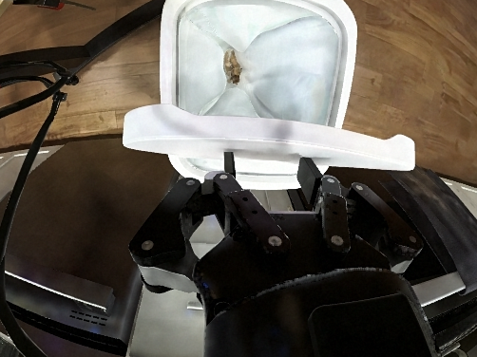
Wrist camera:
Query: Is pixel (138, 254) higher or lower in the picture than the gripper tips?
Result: Pixel (138, 254) is lower in the picture.
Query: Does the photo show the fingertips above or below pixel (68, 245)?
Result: In the photo, the fingertips are above pixel (68, 245).
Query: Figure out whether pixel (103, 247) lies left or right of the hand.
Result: From what I can see, left.
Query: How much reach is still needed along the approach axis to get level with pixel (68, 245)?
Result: Still 89mm.
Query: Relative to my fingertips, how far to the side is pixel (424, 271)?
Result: Close to 369mm right.
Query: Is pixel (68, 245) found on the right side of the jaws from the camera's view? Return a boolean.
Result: false
